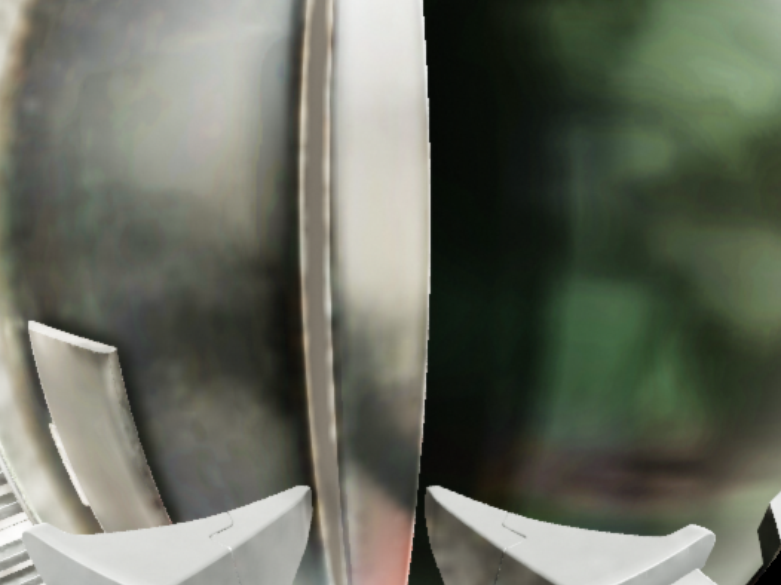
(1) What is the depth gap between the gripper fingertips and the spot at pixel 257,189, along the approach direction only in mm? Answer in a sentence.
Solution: Ignoring sideways offset, the spot at pixel 257,189 is ahead of the fingertips along the tool axis by 8 millimeters.
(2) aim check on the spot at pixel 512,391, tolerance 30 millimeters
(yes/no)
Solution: no
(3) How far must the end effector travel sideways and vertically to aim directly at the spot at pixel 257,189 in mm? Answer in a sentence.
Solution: Lining up the fingers on the spot at pixel 257,189 means moving them 34 millimeters left and 94 millimeters up.
